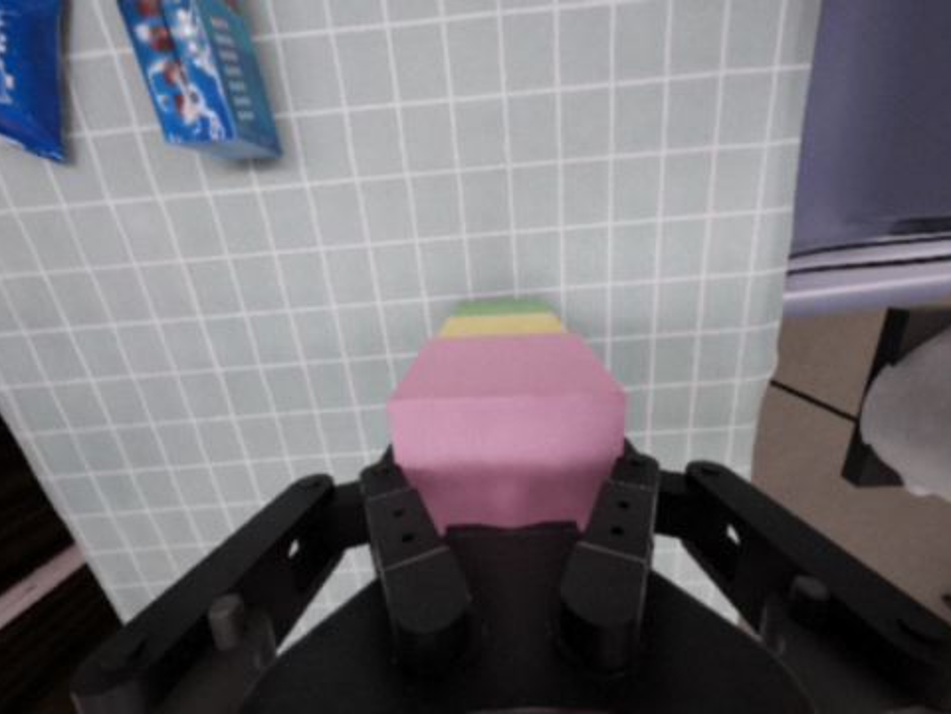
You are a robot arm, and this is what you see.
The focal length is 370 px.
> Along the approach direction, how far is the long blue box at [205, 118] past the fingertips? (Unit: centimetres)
11.1 centimetres
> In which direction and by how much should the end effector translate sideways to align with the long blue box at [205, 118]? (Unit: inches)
left 7.2 inches
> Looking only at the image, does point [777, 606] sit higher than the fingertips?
no
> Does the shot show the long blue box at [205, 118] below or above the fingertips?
above
